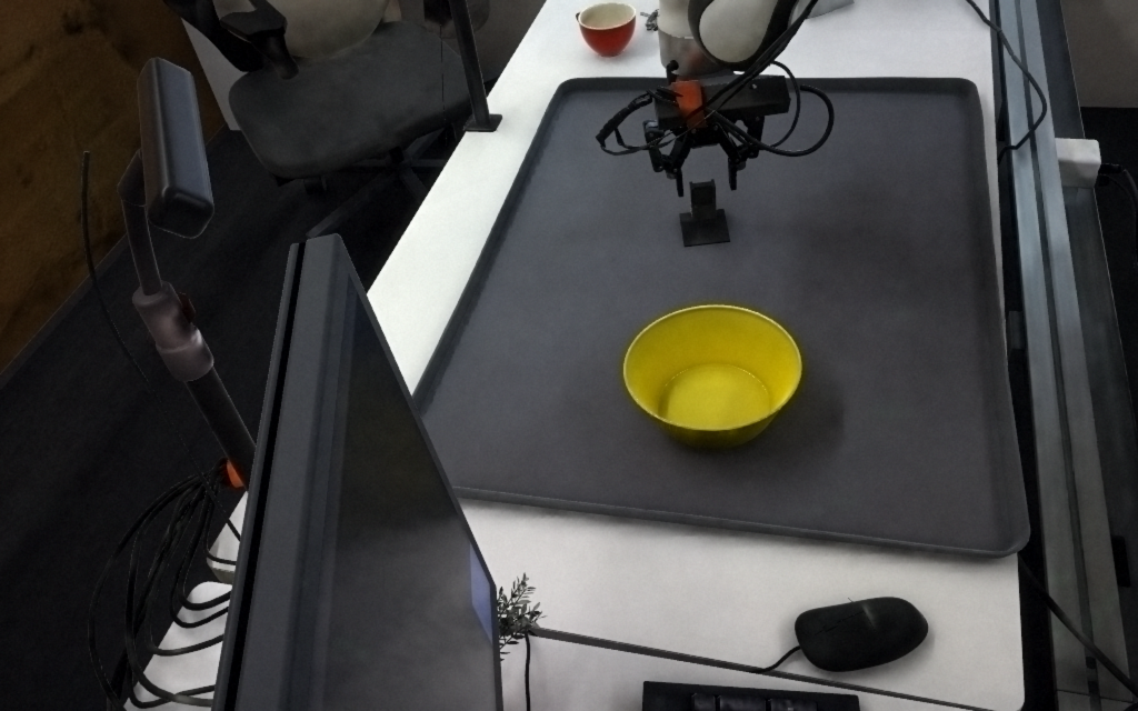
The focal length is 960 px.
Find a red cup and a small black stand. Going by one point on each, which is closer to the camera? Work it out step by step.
Red cup: at (608, 24), depth ≈ 161.6 cm
Small black stand: at (708, 224), depth ≈ 122.8 cm
Compare the depths: 122.8 < 161.6
Closer: small black stand
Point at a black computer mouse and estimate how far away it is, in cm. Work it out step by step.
Location: (892, 621)
Edges: (800, 647), (924, 616)
Apparent span = √((924 − 800)² + (647 − 616)²) = 128 px
True span ≈ 10.8 cm
Depth = focal length × true span / apparent span = 960 × 10.8 / 128 = 81.0 cm
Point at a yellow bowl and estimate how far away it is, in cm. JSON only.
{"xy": [675, 363], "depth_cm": 104.6}
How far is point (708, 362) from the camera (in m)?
1.05
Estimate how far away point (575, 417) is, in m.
1.03
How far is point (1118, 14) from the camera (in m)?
2.41
